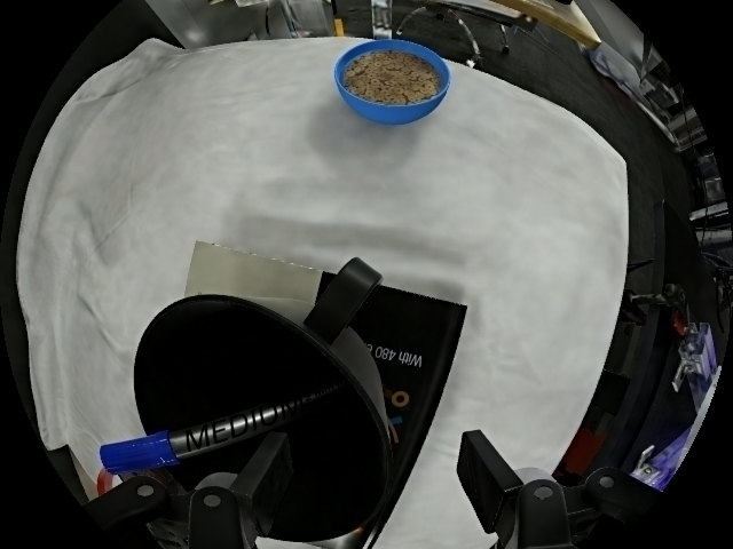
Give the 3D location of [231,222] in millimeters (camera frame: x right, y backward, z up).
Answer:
(-121, -202, 47)

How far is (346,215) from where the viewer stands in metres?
0.19

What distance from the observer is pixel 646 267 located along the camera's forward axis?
83.3 cm

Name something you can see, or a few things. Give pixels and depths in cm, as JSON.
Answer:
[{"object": "blue bowl", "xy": [395, 93], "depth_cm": 17.1}, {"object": "marker pen", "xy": [252, 416], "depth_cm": 10.2}]

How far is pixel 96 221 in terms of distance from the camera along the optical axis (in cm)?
22.1

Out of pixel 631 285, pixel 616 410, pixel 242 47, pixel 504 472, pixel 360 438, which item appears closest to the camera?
pixel 504 472

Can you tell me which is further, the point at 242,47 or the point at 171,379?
the point at 242,47

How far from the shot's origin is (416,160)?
0.647 ft

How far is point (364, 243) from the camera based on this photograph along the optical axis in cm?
19.5

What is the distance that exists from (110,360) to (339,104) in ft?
1.39

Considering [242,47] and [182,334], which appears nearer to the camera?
[182,334]

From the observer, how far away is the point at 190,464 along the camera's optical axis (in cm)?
8.9

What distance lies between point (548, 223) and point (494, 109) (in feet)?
0.41

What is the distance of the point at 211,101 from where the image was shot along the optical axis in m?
0.21

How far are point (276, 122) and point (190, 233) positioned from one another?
0.14m

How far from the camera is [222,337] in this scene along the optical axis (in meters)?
0.15

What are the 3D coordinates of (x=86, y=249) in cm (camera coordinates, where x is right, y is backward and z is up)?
(-42.3, -21.1, 3.7)

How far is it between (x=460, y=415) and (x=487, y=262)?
129 mm
